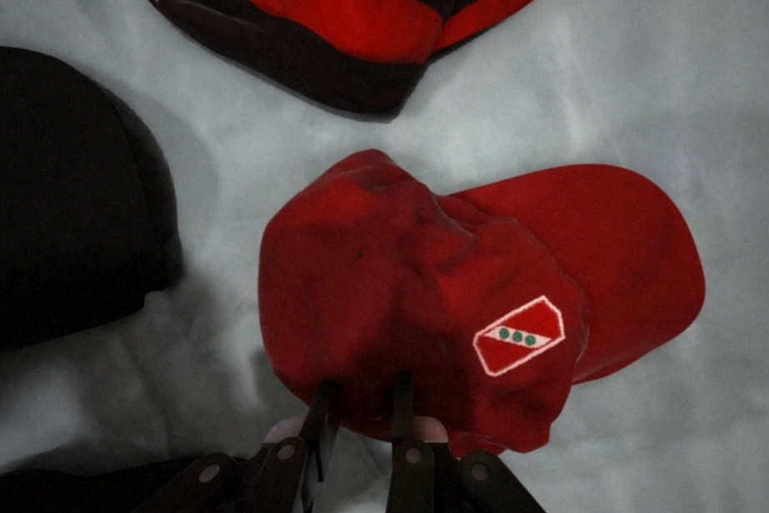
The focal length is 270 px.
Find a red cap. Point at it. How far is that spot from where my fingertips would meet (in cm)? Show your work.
Where the fingertips would meet: pixel (370, 384), depth ≈ 12.7 cm
Red cap: pixel (551, 297), depth ≈ 15.1 cm
Ahead = object depth − fingertip depth = 15.1 − 12.7 = 2.4 cm
Right of the fingertips ≈ 9.9 cm
Down from the fingertips ≈ -3.8 cm
Total distance = √(ahead² + right² + down²) = √(2.4² + 9.9² + (-3.8)²) = 10.9 cm
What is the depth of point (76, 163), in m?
0.14
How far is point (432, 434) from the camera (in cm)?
9.1
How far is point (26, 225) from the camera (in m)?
0.14
